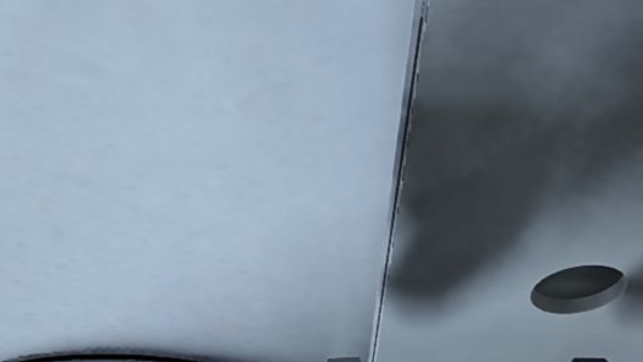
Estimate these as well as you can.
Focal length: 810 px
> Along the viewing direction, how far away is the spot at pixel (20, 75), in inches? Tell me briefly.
Measured from the camera, the spot at pixel (20, 75) is 5.9 in away.
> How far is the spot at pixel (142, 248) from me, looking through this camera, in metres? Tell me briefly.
The depth of the spot at pixel (142, 248) is 0.200 m.
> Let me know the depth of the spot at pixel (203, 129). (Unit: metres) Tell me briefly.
The spot at pixel (203, 129) has a depth from the camera of 0.163 m.
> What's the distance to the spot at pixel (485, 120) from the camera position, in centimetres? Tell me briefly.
In camera coordinates, the spot at pixel (485, 120) has a depth of 12.5 cm.
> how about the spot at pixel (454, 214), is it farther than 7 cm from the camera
Yes.
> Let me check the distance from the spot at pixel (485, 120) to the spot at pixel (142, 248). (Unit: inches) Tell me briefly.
Between the spot at pixel (485, 120) and the spot at pixel (142, 248), the distance is 4.2 in.
